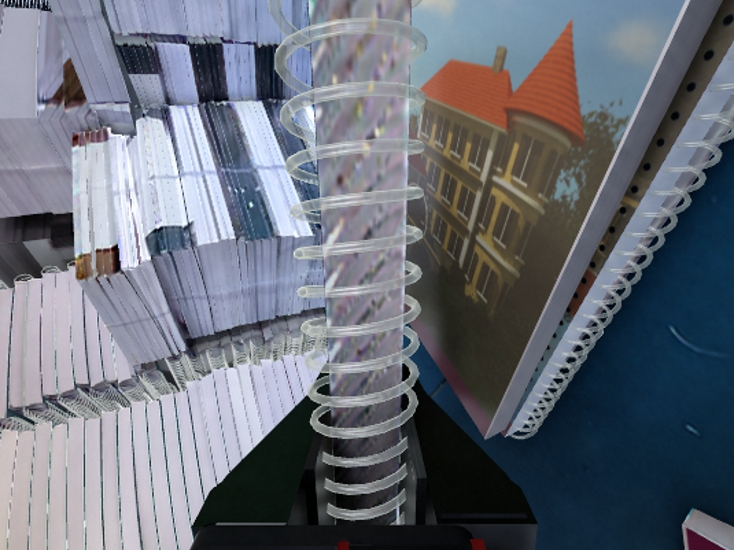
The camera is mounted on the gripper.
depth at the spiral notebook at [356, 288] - 0.09 m
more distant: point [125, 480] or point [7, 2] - point [7, 2]
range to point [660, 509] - 0.23 m
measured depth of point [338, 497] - 0.14 m
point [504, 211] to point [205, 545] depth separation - 0.14 m
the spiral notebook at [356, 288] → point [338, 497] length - 0.09 m
